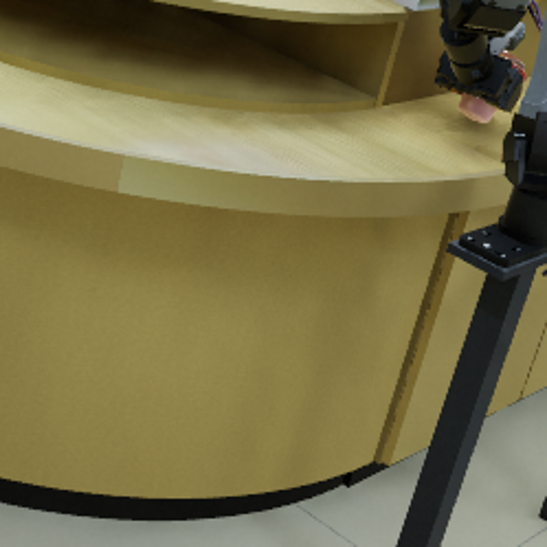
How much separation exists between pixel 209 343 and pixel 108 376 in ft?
0.466

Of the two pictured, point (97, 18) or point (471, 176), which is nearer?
point (471, 176)

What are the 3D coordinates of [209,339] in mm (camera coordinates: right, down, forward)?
(-85, 88, 1941)

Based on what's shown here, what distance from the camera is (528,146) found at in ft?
5.634

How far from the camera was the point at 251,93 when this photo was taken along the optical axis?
6.564ft

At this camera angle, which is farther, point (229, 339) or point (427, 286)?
point (427, 286)

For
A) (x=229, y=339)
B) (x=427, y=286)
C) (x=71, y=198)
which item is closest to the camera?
(x=71, y=198)

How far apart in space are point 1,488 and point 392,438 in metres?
0.602

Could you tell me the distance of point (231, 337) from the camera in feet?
6.402

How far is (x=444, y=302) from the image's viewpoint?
2.144 m

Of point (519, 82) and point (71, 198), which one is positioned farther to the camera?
point (519, 82)

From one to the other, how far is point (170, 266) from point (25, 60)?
34.2 centimetres

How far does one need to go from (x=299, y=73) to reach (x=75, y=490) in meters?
0.685

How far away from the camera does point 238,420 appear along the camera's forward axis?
2.026 metres

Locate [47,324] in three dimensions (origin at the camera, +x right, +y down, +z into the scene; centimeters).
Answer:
(-29.7, 6.6, 189.4)

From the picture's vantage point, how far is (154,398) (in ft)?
6.441

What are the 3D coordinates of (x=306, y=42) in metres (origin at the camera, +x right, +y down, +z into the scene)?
(0.049, -0.345, 2.168)

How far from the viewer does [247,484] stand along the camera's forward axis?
209.4 centimetres

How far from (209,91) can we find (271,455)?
0.530 m

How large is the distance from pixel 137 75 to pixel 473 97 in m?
0.498

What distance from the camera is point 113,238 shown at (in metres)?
1.844

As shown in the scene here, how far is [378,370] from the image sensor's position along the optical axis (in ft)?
7.041

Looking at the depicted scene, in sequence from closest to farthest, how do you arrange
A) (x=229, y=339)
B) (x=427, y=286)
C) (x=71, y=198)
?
(x=71, y=198) < (x=229, y=339) < (x=427, y=286)
